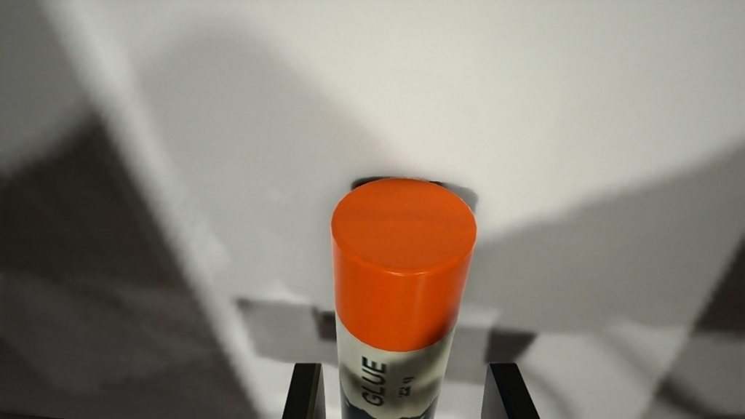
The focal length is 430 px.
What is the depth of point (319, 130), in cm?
8.3
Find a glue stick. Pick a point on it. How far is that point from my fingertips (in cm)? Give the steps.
Where the fingertips would meet: at (402, 382), depth ≈ 11.5 cm
Glue stick: at (385, 327), depth ≈ 7.6 cm
Forward = object depth − fingertip depth = 7.6 − 11.5 = -3.9 cm
Right of the fingertips ≈ -0.5 cm
Down from the fingertips ≈ -2.5 cm
Straight-line distance = √(forward² + right² + down²) = √((-3.9)² + (-0.5)² + (-2.5)²) = 4.7 cm
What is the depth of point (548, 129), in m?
0.08
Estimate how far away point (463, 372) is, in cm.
12.8
